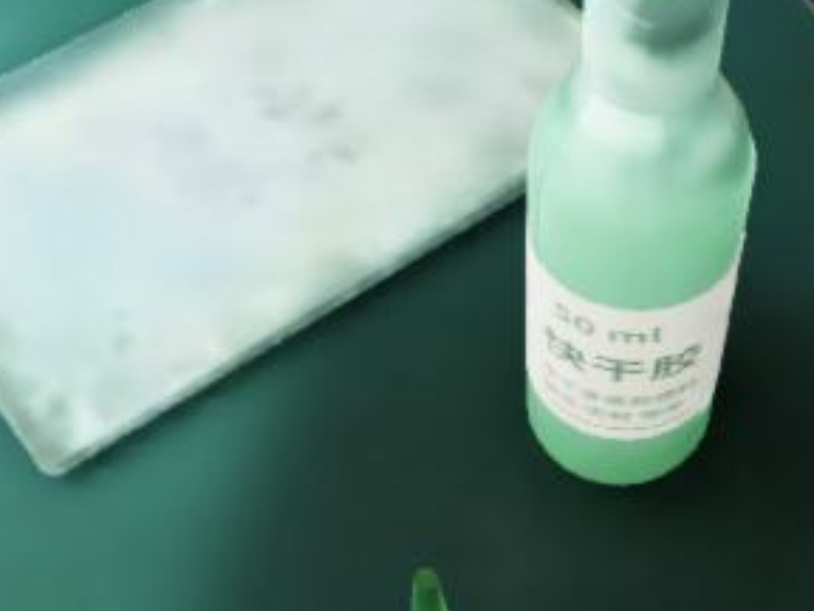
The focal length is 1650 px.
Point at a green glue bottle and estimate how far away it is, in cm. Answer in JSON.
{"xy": [597, 380], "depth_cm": 27.7}
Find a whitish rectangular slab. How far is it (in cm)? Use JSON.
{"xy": [374, 131], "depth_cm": 35.2}
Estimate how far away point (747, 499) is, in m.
0.310
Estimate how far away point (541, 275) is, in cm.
26.5
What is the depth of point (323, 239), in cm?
33.7
